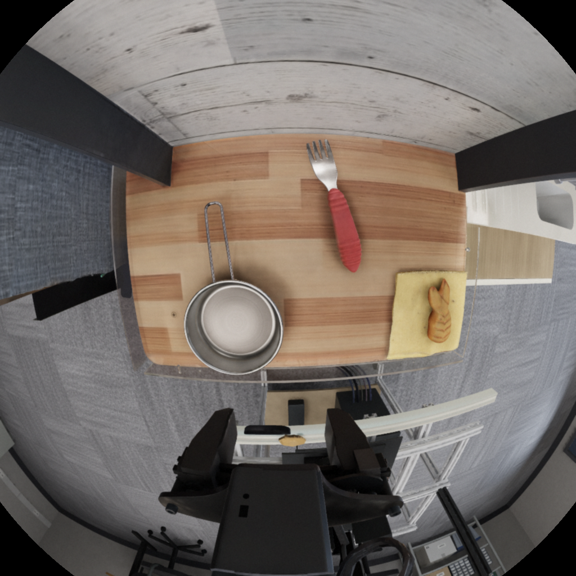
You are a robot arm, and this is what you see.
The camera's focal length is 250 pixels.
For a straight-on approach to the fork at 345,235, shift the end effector 5.7 cm to the right and 11.5 cm up.
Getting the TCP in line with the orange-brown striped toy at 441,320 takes 17.2 cm to the right and 3.0 cm up.
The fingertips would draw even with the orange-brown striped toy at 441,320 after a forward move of 10.8 cm.
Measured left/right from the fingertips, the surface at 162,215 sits 12.9 cm to the left.
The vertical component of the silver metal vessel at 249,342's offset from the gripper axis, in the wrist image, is 0.2 cm up.
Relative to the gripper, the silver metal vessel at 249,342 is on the left.
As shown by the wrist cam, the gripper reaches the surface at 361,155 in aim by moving up.
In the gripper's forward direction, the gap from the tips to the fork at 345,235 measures 11.1 cm.
